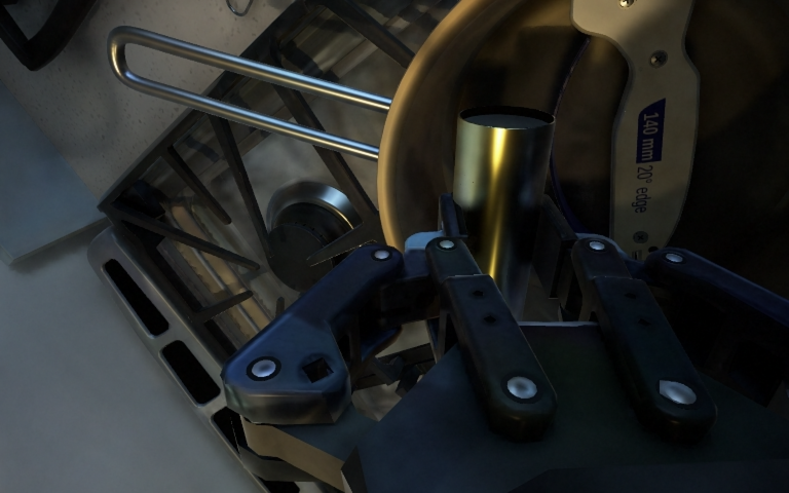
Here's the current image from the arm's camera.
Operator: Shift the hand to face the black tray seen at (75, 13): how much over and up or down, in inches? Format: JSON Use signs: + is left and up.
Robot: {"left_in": 11.7, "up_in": 2.4}
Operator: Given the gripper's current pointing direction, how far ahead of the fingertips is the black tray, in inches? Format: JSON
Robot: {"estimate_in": 9.5}
